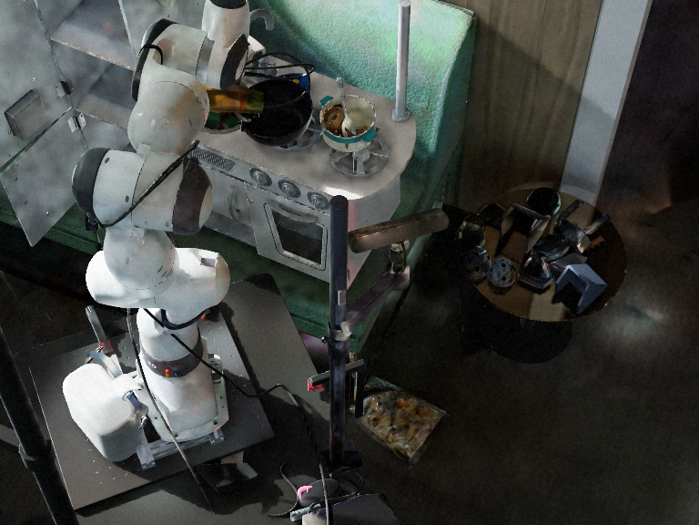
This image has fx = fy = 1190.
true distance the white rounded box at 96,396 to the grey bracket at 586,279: 130 centimetres
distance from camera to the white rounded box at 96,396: 229 centimetres
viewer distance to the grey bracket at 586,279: 298 centimetres
